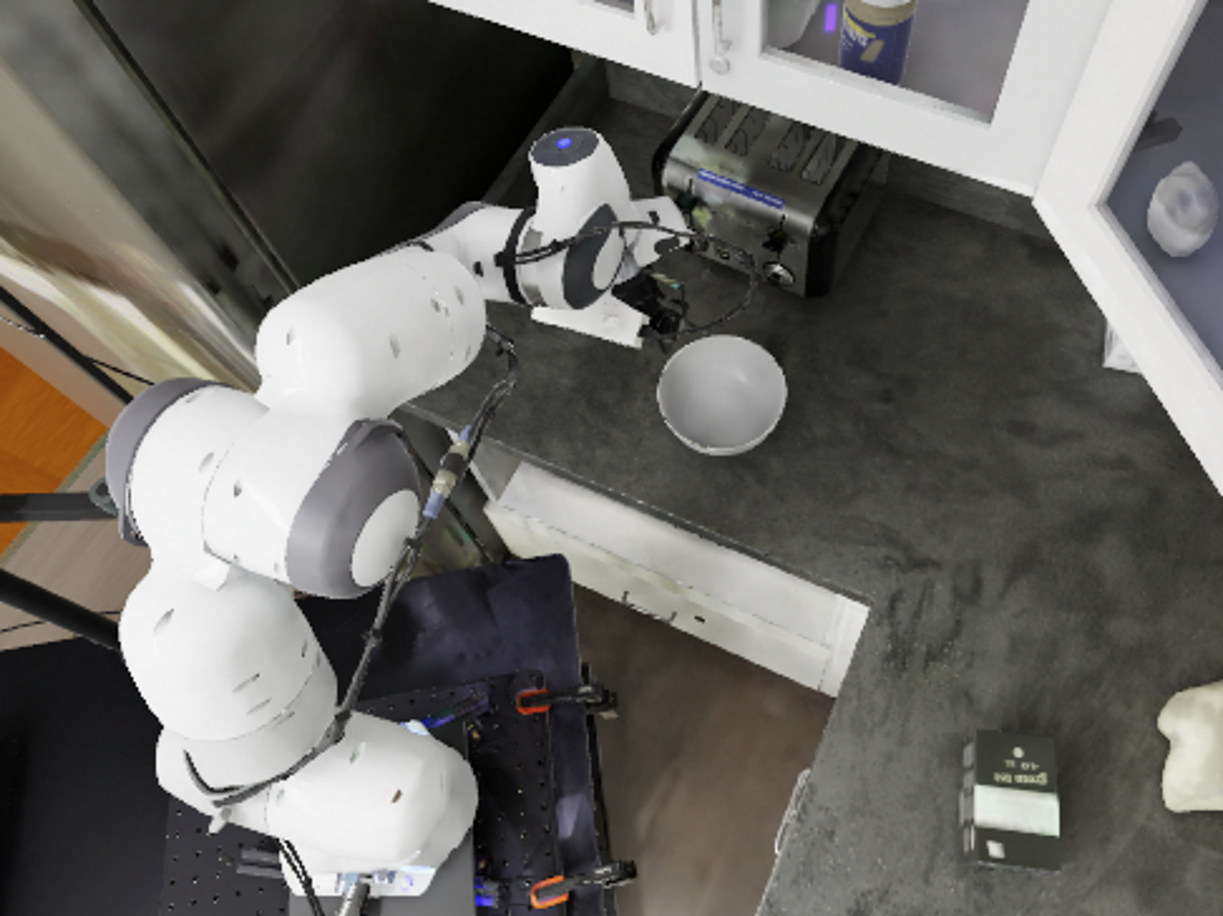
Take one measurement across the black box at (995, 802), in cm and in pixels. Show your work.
True size ≈ 10.0 cm
Opposite edges: (961, 802), (1056, 802)
Size in the image = 1056 − 961 = 95 px
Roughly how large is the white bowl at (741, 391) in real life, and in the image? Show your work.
True size ≈ 16.7 cm
Opposite edges: (679, 437), (767, 350)
Size in the image = √((767 − 679)² + (437 − 350)²) = 124 px
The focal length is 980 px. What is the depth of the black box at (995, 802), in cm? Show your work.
Distance = focal length × true size / size in the image = 980 × 10.0 / 95 = 103.2 cm
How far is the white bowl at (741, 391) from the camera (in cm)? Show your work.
Distance = focal length × true size / size in the image = 980 × 16.7 / 124 = 132.0 cm
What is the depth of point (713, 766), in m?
1.932
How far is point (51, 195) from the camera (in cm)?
90.1
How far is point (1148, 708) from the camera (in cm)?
114.9
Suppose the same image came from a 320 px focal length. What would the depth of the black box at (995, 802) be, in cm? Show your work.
Distance = focal length × true size / size in the image = 320 × 10.0 / 95 = 33.7 cm
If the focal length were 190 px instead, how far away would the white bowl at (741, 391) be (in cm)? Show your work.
Distance = focal length × true size / size in the image = 190 × 16.7 / 124 = 25.6 cm
